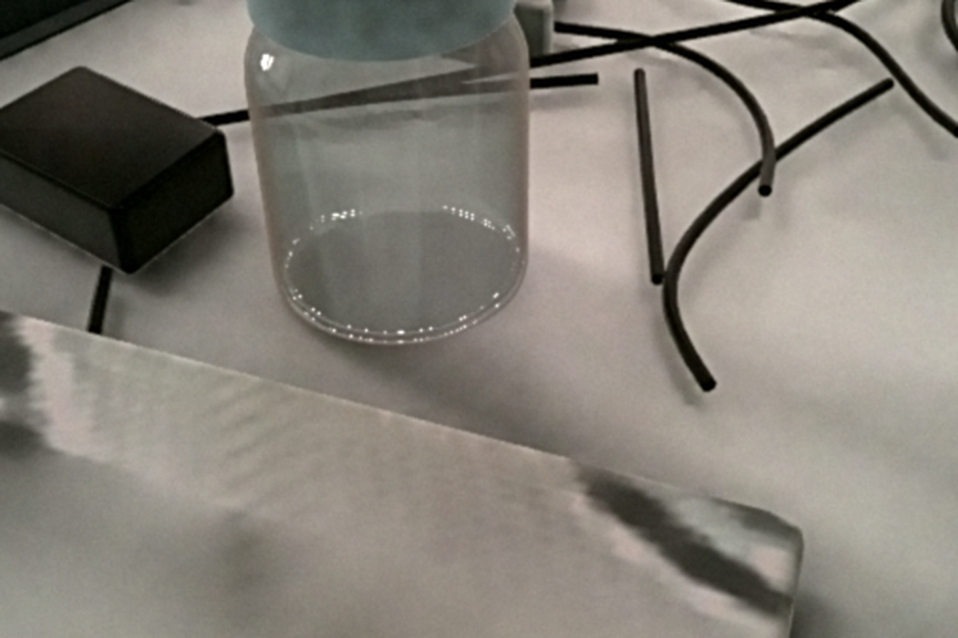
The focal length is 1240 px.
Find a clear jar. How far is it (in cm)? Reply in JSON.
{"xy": [356, 209], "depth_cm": 28.3}
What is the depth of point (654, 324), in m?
0.318
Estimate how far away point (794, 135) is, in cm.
37.8
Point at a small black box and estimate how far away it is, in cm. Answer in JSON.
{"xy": [103, 167], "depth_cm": 33.7}
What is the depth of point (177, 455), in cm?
25.5
